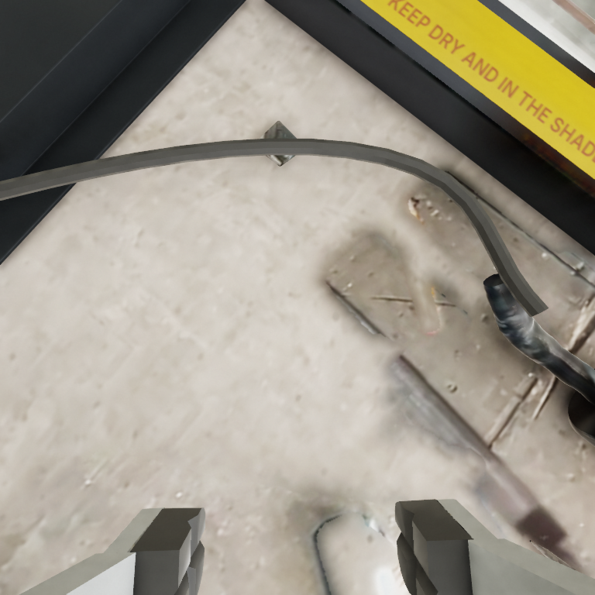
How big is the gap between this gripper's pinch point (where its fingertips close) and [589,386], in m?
0.164

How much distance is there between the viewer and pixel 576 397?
0.159 meters

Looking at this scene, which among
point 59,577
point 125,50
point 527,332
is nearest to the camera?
point 59,577

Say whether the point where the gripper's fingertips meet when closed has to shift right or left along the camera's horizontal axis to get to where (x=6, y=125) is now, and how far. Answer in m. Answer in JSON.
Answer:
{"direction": "left", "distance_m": 0.145}

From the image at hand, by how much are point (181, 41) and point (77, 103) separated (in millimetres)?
73

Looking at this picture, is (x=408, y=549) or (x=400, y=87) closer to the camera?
(x=408, y=549)

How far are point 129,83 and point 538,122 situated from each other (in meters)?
0.230

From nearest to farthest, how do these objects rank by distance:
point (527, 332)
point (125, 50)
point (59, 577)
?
point (59, 577)
point (527, 332)
point (125, 50)

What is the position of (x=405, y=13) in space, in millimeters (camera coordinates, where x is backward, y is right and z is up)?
(-149, 57, 151)

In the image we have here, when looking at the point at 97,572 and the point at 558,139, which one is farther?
the point at 558,139

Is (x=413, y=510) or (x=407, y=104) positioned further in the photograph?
(x=407, y=104)

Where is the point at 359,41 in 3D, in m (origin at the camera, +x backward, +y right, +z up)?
(-0.159, 0.036, 0.146)

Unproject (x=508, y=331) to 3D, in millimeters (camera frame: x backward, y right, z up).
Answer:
(-144, 109, -18)

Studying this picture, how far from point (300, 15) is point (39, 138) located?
168mm

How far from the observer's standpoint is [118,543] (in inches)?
2.18

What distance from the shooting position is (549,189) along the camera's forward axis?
15.7 cm

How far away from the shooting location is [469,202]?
13.3 cm

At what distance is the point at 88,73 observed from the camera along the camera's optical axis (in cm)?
15.4

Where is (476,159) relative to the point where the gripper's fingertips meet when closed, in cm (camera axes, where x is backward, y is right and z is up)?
(-10.0, 10.9, 14.5)

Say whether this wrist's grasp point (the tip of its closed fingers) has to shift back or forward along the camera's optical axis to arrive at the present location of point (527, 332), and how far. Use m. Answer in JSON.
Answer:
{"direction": "forward", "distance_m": 0.069}

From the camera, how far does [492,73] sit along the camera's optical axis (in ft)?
0.484

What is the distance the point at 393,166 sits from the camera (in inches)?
5.48

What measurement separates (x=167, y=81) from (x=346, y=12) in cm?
10.9

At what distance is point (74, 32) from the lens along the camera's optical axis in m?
0.142

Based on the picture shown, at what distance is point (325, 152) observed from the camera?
0.457ft

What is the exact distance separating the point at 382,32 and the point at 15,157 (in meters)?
0.208
